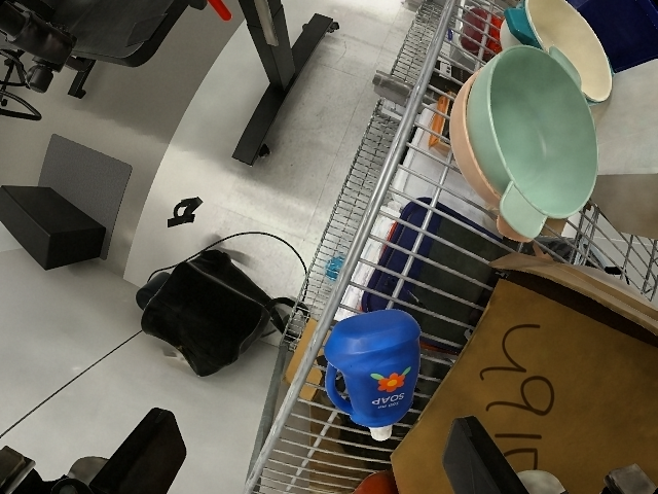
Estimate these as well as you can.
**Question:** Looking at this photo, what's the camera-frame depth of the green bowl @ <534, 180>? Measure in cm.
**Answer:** About 18.2 cm from the camera.

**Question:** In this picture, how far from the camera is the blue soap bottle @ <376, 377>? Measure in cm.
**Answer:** I'd say 17.9 cm.

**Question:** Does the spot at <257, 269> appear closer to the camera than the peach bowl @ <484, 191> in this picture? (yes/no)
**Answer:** No

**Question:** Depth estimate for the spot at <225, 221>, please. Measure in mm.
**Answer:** 928 mm, roughly.

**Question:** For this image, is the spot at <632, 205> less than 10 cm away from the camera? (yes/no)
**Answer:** No

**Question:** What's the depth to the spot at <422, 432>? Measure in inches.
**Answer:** Roughly 8.5 in.

